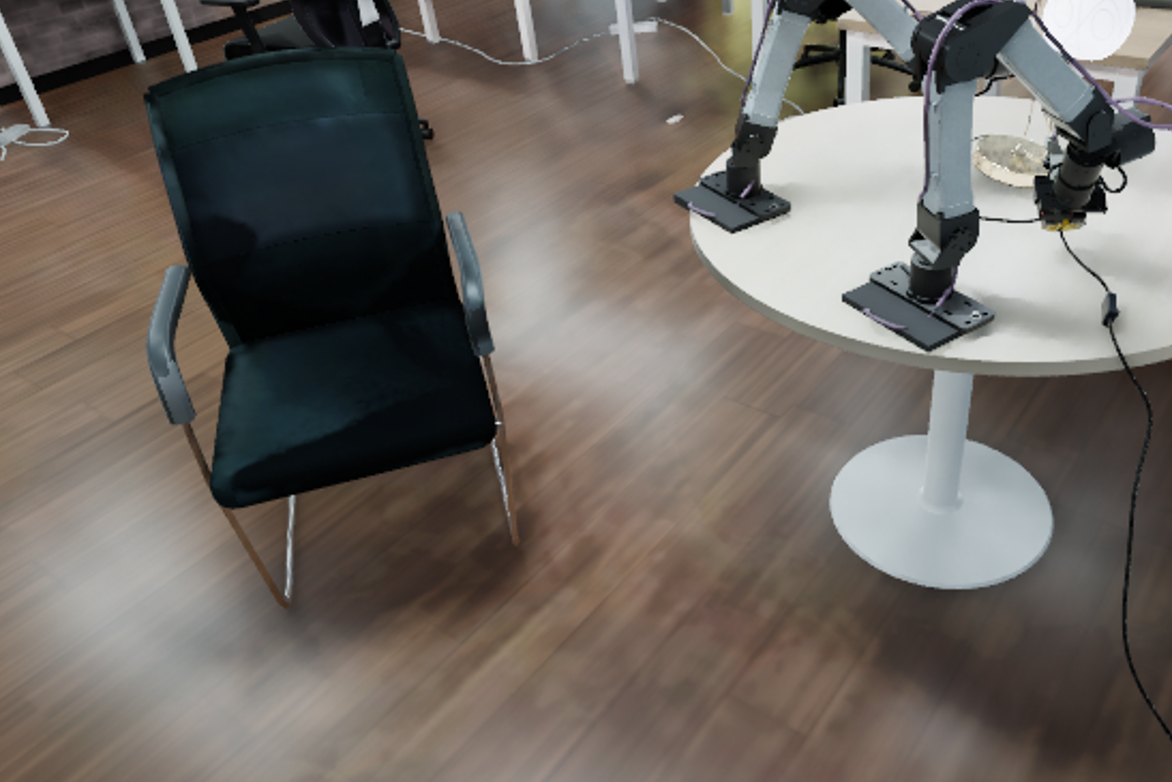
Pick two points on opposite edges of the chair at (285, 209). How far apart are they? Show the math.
Actual size ≈ 86.5 cm
Endpoints: (244, 56), (358, 479)
Size in the image = √((358 − 244)² + (479 − 56)²) = 438 px
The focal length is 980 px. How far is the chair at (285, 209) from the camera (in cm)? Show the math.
Depth = focal length × actual size / size in the image = 980 × 86.5 / 438 = 193.5 cm
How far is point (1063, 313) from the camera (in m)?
1.429
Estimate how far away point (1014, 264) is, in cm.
155.2
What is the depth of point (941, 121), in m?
1.283
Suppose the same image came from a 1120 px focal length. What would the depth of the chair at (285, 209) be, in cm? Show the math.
Depth = focal length × actual size / size in the image = 1120 × 86.5 / 438 = 221.2 cm
